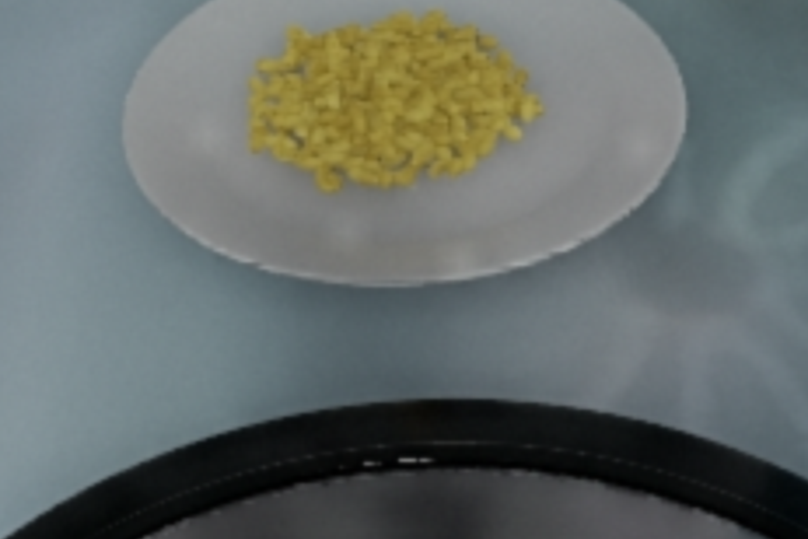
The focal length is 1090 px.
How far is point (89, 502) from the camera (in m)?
0.179
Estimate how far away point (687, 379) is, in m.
0.241
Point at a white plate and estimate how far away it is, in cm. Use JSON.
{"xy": [197, 141], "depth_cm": 27.7}
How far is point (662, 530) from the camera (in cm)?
17.2
